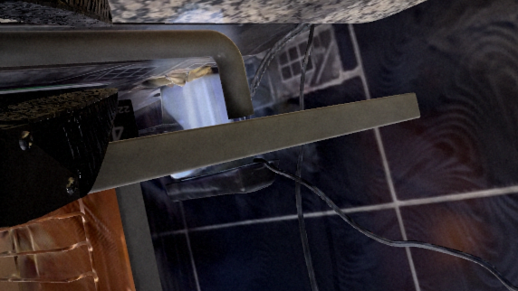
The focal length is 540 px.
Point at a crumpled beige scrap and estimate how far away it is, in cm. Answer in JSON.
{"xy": [158, 82], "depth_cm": 75.2}
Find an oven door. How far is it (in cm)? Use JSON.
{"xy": [303, 127], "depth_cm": 29.9}
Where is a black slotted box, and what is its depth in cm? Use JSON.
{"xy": [183, 190], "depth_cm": 82.3}
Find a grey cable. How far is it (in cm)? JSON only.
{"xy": [277, 44], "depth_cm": 65.7}
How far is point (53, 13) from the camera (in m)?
0.156
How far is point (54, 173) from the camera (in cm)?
14.3
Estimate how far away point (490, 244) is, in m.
0.552
